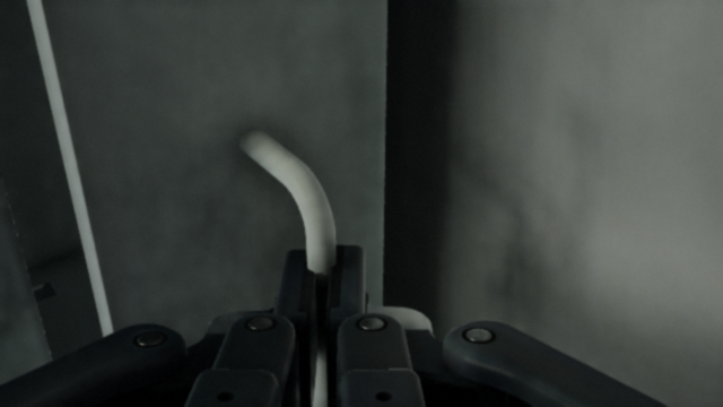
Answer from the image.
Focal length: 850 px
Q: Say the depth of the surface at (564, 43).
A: about 18.0 centimeters
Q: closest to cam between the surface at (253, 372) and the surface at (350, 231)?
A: the surface at (253, 372)
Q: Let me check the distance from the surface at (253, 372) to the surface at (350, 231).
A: about 9.6 centimeters
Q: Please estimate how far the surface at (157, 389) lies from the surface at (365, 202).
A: about 9.1 centimeters
